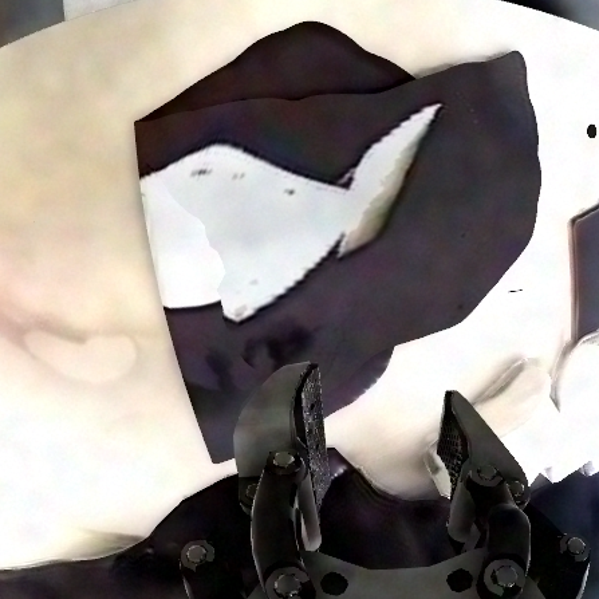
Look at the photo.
- Please estimate how far the point at <316, 215> lies from the black garment at pixel <287, 207>.
- 1.9 centimetres
- Check which of the point at <314, 59> and the point at <229, 296> is farther from the camera.
- the point at <229, 296>
- Guess how far the black garment at pixel <287, 207> is from the lens.
- 23.6 centimetres
- Distance of the point at <178, 354> relative to the point at <314, 59>?
- 20.9 centimetres
- Is it the point at <211, 417> or the point at <480, 97> that's farther from the camera?
- the point at <211, 417>
